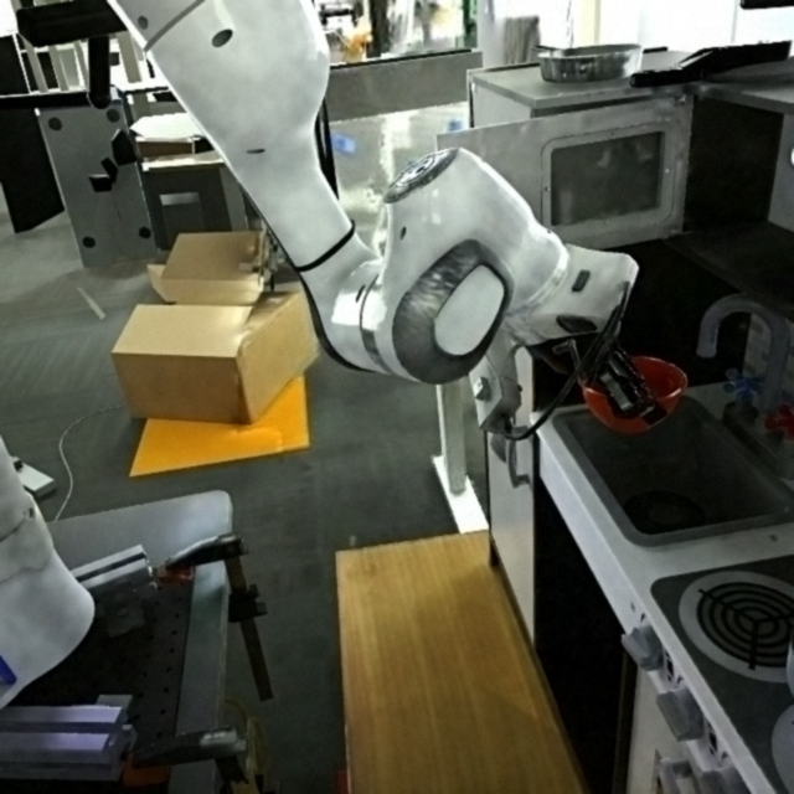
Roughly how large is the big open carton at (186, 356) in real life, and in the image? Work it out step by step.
True size: about 77.3 cm
Edges: (111, 355), (306, 359)
Size in pixels = sqrt((306 - 111)^2 + (359 - 355)^2) = 195 px
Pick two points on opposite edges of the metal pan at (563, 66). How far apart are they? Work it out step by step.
True size: about 10.9 cm
Edges: (539, 65), (641, 62)
Size in pixels = sqrt((641 - 539)^2 + (65 - 62)^2) = 102 px
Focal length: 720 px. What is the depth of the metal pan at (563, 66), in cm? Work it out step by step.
Depth = focal length * true size / size in pixels = 720 * 10.9 / 102 = 76.9 cm
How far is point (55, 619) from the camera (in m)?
0.682
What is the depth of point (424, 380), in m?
0.548
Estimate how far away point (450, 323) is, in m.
0.526
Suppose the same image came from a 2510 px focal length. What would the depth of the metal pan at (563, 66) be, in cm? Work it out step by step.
Depth = focal length * true size / size in pixels = 2510 * 10.9 / 102 = 268.2 cm
